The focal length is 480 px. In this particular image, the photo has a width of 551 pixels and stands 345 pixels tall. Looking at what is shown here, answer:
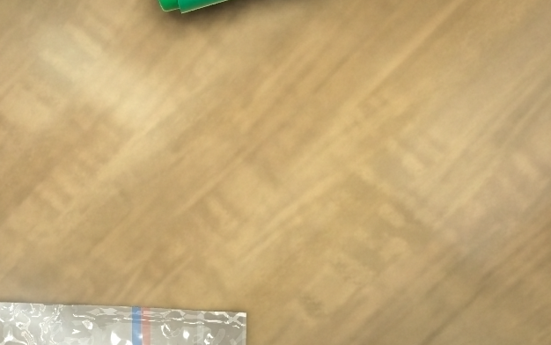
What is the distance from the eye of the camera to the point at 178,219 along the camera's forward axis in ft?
0.47

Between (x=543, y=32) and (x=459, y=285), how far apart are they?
0.241 ft

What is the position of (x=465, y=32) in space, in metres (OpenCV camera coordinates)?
(0.050, -0.038, 0.147)

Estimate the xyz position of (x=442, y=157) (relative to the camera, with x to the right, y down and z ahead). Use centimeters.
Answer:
(4.6, -0.3, 14.9)

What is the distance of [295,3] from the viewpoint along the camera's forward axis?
14.4 centimetres

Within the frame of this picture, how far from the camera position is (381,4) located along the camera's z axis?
0.14 metres

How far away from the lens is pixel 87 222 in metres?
0.14

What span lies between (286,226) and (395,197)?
0.03m

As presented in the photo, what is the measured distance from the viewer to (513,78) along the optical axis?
0.489 feet

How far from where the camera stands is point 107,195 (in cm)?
14.2

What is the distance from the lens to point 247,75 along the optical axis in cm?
14.3

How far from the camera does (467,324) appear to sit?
0.498ft

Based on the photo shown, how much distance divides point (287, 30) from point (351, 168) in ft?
0.14

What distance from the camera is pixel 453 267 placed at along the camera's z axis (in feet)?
0.49

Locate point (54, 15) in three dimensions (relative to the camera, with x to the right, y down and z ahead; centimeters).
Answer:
(-6.7, -4.7, 13.8)
